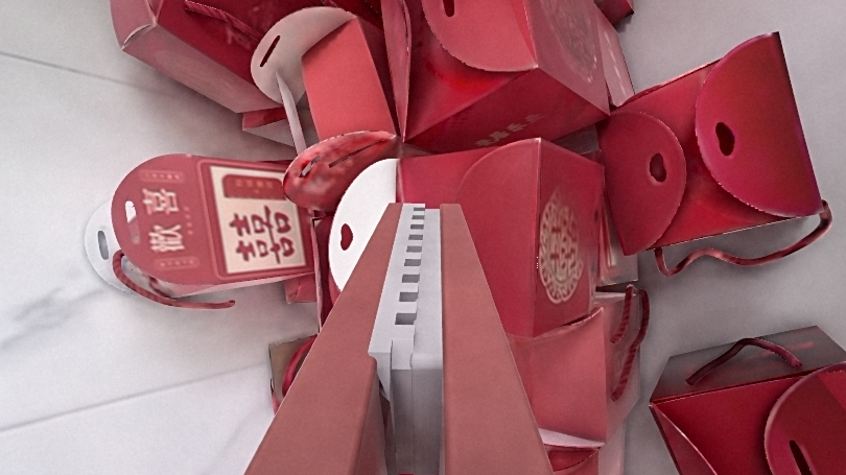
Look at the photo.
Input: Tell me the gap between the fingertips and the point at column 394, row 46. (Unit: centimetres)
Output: 17.7cm
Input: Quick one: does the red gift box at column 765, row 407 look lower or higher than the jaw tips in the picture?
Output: Lower
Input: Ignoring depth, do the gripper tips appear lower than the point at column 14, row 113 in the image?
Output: Yes
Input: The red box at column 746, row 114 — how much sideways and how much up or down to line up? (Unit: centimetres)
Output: Right by 14.9cm; up by 1.1cm
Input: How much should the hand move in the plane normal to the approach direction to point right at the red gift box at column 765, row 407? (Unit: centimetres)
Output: Right by 17.0cm; down by 12.0cm
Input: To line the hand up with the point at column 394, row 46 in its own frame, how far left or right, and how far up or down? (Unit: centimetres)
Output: Left by 2.1cm; up by 4.0cm
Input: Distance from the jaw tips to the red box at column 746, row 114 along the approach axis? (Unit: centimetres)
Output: 12.5cm
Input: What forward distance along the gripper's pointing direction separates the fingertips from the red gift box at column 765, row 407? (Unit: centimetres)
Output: 6.5cm
